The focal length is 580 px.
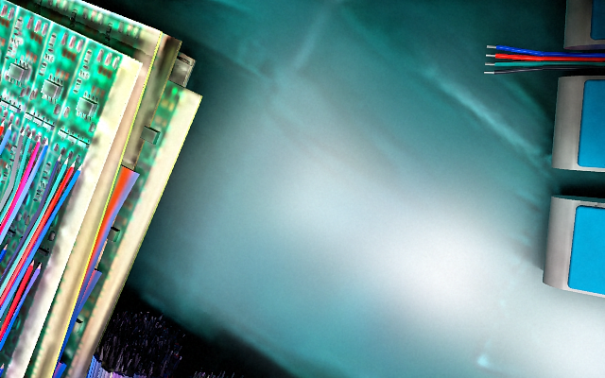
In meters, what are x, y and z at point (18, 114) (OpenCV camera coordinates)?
(-0.078, -0.020, 0.159)

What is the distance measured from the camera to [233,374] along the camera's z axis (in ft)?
0.642

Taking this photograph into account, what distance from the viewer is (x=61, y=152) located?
156mm

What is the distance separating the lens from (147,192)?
170 mm

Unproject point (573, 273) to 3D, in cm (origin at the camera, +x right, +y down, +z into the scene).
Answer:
(7.0, 2.2, 15.0)

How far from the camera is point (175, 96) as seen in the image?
0.166 m

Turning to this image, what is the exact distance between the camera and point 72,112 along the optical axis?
0.155 meters

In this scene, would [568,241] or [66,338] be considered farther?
[66,338]

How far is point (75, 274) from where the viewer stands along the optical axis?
6.51 inches

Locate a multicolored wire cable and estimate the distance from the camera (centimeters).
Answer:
(571, 63), 15.9 centimeters

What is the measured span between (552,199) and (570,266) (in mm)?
19

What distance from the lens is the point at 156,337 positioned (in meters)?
0.201

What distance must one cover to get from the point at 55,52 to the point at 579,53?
0.468 feet

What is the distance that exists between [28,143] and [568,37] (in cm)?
14.7

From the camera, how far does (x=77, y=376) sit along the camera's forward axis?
18.1 centimetres

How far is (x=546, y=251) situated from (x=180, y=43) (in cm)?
11.8

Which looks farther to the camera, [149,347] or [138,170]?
[149,347]

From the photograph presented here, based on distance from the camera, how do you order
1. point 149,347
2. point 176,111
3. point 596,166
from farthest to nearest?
point 149,347 > point 176,111 > point 596,166
